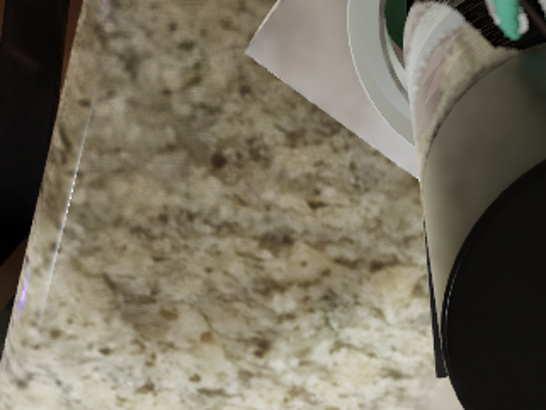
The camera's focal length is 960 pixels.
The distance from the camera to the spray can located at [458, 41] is 18.4 centimeters.
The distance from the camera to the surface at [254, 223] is 42.6 centimeters.
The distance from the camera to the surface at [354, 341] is 44.2 centimeters.
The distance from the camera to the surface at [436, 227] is 13.3 centimeters.
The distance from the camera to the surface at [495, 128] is 12.9 centimeters.
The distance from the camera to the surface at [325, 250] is 42.7 centimeters.
